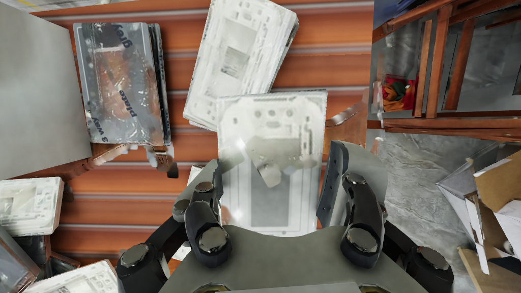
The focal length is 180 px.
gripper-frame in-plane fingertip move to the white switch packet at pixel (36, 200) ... Left 28.0 cm / down 7.9 cm
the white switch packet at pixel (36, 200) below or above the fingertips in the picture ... Below
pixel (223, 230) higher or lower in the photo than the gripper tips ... Lower
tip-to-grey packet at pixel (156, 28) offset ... Left 11.9 cm / up 10.7 cm / forward 10.4 cm
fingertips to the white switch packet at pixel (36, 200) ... 29.5 cm
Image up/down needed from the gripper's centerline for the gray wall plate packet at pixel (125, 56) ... Up
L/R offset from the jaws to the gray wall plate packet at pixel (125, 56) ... Left 14.7 cm
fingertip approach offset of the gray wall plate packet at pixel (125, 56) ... 8.5 cm
